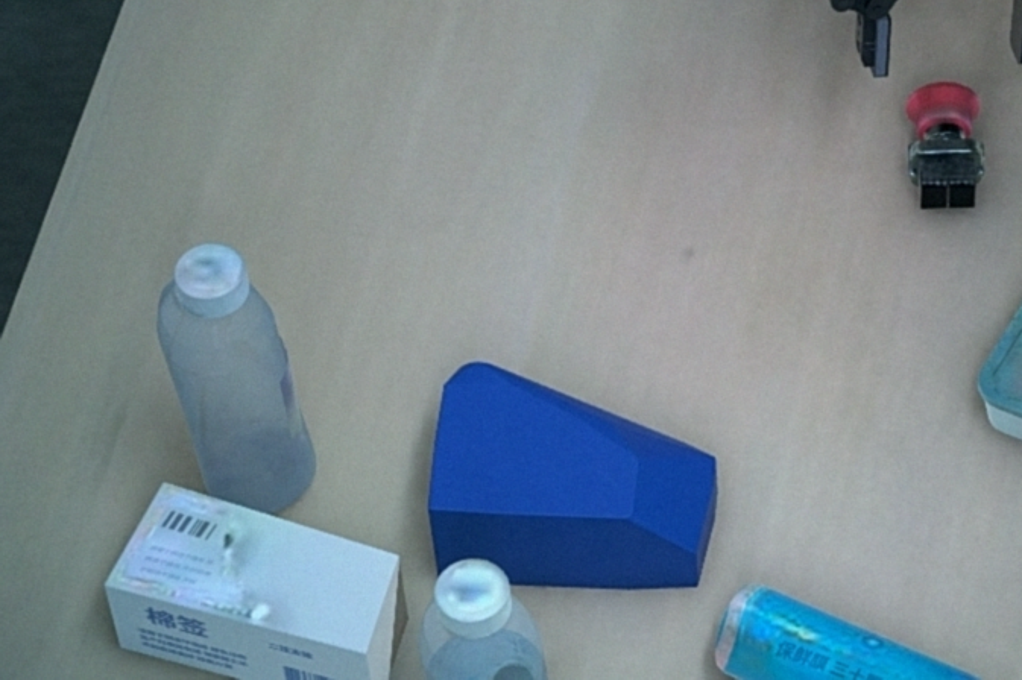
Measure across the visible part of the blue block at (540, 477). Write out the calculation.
Physical span ≈ 14.0 cm
Edges: (431, 466), (716, 497)
Span in the image = √((716 - 431)² + (497 - 466)²) = 287 px
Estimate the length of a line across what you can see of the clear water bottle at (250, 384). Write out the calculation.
Physical span ≈ 5.6 cm
Edges: (180, 407), (291, 372)
Span in the image = √((291 - 180)² + (407 - 372)²) = 116 px
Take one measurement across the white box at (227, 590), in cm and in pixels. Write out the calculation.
Physical span ≈ 13.9 cm
Edges: (120, 557), (399, 644)
Span in the image = √((399 - 120)² + (644 - 557)²) = 292 px
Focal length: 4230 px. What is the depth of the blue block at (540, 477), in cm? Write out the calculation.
Distance from the camera = focal length · physical span / span in the image = 4230 · 14.0 / 287 = 206.3 cm
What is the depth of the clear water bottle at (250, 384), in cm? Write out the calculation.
Distance from the camera = focal length · physical span / span in the image = 4230 · 5.6 / 116 = 204.2 cm
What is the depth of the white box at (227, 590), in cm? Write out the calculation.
Distance from the camera = focal length · physical span / span in the image = 4230 · 13.9 / 292 = 201.4 cm
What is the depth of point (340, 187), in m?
2.22
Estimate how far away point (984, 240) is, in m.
2.19
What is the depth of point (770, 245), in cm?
219.6
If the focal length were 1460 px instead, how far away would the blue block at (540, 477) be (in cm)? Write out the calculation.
Distance from the camera = focal length · physical span / span in the image = 1460 · 14.0 / 287 = 71.2 cm
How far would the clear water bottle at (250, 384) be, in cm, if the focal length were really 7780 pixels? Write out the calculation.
Distance from the camera = focal length · physical span / span in the image = 7780 · 5.6 / 116 = 375.6 cm
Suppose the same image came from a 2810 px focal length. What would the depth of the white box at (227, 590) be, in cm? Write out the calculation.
Distance from the camera = focal length · physical span / span in the image = 2810 · 13.9 / 292 = 133.8 cm
